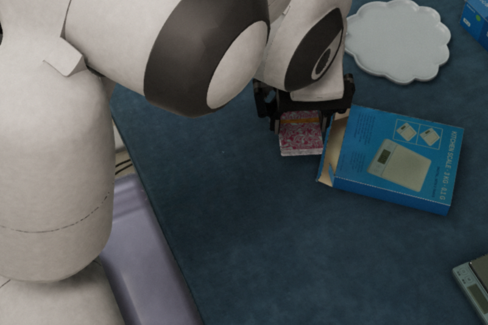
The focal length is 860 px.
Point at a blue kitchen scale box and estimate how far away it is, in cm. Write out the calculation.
Position in the image: (363, 142)
Opposite edges: (324, 141), (456, 172)
Size in the image = √((456 − 324)² + (172 − 141)²) = 136 px
Actual size ≈ 19.7 cm
Distance = focal length × actual size ÷ size in the image = 860 × 19.7 ÷ 136 = 124.6 cm
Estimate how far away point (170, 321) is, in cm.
148.4
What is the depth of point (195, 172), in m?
1.256
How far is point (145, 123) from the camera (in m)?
1.309
